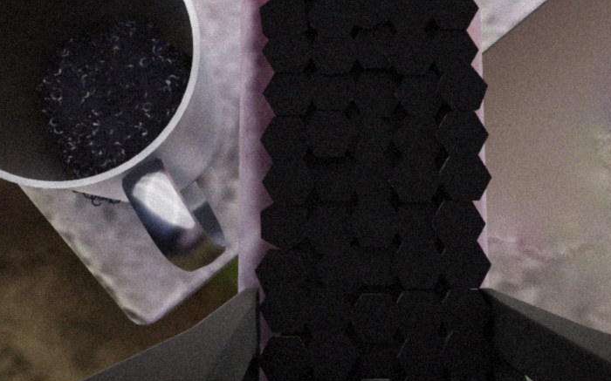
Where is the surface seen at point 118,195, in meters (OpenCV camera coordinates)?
(-0.069, 0.002, 0.228)

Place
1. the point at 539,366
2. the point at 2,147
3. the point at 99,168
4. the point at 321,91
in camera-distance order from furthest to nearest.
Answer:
1. the point at 99,168
2. the point at 2,147
3. the point at 321,91
4. the point at 539,366

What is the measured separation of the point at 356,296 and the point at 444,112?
0.126 ft

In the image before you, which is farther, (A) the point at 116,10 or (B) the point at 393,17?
(A) the point at 116,10

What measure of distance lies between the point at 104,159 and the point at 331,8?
0.148 m

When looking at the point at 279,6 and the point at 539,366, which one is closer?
the point at 539,366

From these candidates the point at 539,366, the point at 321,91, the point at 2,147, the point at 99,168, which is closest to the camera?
the point at 539,366

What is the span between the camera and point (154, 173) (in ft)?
0.599

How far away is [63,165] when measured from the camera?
0.258 meters

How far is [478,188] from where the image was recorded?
0.114 metres

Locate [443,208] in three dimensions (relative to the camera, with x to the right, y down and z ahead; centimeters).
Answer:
(2.5, 0.3, 11.4)

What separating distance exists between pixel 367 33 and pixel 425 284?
4.8 cm

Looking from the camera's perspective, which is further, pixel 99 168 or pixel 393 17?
pixel 99 168

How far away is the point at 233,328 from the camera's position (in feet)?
0.302

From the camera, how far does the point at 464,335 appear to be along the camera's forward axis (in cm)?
11.2

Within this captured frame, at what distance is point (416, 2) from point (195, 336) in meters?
0.074

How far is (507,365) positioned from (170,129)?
4.34 inches

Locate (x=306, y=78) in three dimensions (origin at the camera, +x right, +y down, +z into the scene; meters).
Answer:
(0.000, -0.021, 0.117)

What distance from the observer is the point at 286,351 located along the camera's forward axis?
0.367 ft

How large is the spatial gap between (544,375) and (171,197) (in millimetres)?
117

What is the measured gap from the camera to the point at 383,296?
0.368ft

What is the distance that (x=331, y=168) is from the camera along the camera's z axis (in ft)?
0.382

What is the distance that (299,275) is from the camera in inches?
4.48
